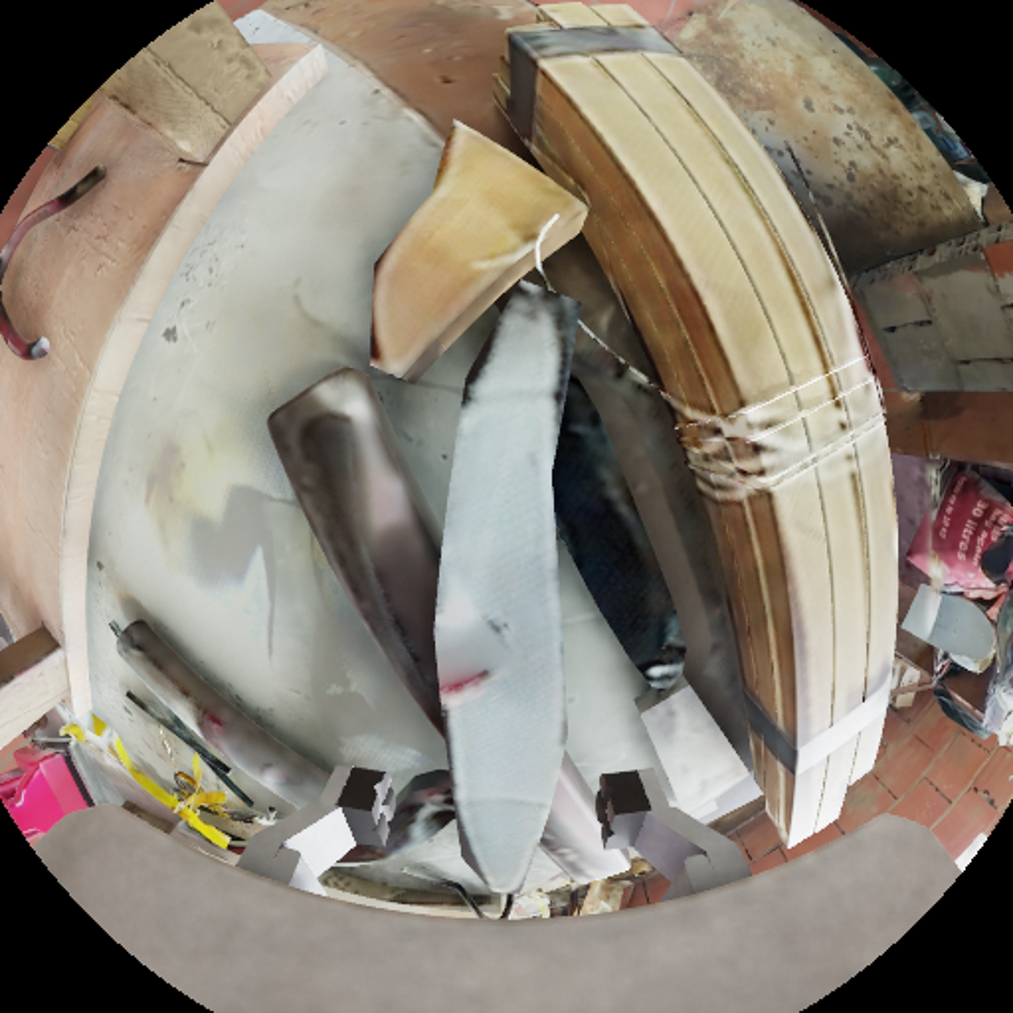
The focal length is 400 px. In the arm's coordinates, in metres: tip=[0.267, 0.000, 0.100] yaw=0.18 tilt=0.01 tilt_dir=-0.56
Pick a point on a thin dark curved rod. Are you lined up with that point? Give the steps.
Thin dark curved rod: at (204, 752)
Where the gripper would land: (495, 755)
Error right in the picture ≈ -0.144 m
Error up in the picture ≈ -0.046 m
Picture right, in the arm's axes = (cos(yaw), sin(yaw)) = (cos(0.18), sin(0.18)) = (0.984, 0.179)
Picture up, in the arm's axes = (-sin(yaw), cos(yaw)) = (-0.179, 0.984)
Move = error right × picture right + error up × picture up = -0.144 × (0.984, 0.179) + (-0.046) × (-0.179, 0.984) = (-0.133, -0.071) m
Goal = tip + move = (0.267, 0.000) + (-0.133, -0.071) = (0.134, -0.071) m
Distance to move = √((-0.133)² + (-0.071)²) = 0.151 m
Lined up (within 0.02 m)? 0.151 ≥ 0.02, so no
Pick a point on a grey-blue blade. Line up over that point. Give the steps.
Grey-blue blade: at (521, 677)
Where the gripper would land: (495, 755)
Error right in the picture ≈ 0.009 m
Error up in the picture ≈ 0.030 m
Picture right, in the arm's axes = (cos(yaw), sin(yaw)) = (cos(0.18), sin(0.18)) = (0.984, 0.179)
Picture up, in the arm's axes = (-sin(yaw), cos(yaw)) = (-0.179, 0.984)
Move = error right × picture right + error up × picture up = 0.009 × (0.984, 0.179) + 0.030 × (-0.179, 0.984) = (0.003, 0.031) m
Goal = tip + move = (0.267, 0.000) + (0.003, 0.031) = (0.270, 0.031) m
Distance to move = √(0.003² + 0.031²) = 0.031 m
Lined up before the move (within 0.02 m)? 0.031 ≥ 0.02, so no
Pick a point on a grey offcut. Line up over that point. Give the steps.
Grey offcut: at (697, 780)
Where the gripper would land: (495, 755)
Error right in the picture ≈ 0.086 m
Error up in the picture ≈ -0.045 m
Picture right, in the arm's axes = (cos(yaw), sin(yaw)) = (cos(0.18), sin(0.18)) = (0.984, 0.179)
Picture up, in the arm's axes = (-sin(yaw), cos(yaw)) = (-0.179, 0.984)
Move = error right × picture right + error up × picture up = 0.086 × (0.984, 0.179) + (-0.045) × (-0.179, 0.984) = (0.093, -0.029) m
Goal = tip + move = (0.267, 0.000) + (0.093, -0.029) = (0.360, -0.029) m
Distance to move = √(0.093² + (-0.029)²) = 0.097 m
Lined up before the move (within 0.02 m)? 0.097 ≥ 0.02, so no
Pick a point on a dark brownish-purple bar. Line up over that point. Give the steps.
Dark brownish-purple bar: at (398, 560)
Where the gripper would land: (495, 755)
Error right in the picture ≈ -0.024 m
Error up in the picture ≈ 0.063 m
Picture right, in the arm's axes = (cos(yaw), sin(yaw)) = (cos(0.18), sin(0.18)) = (0.984, 0.179)
Picture up, in the arm's axes = (-sin(yaw), cos(yaw)) = (-0.179, 0.984)
Move = error right × picture right + error up × picture up = -0.024 × (0.984, 0.179) + 0.063 × (-0.179, 0.984) = (-0.035, 0.058) m
Goal = tip + move = (0.267, 0.000) + (-0.035, 0.058) = (0.232, 0.058) m
Distance to move = √((-0.035)² + 0.058²) = 0.068 m
Lined up before the move (within 0.02 m)? 0.068 ≥ 0.02, so no
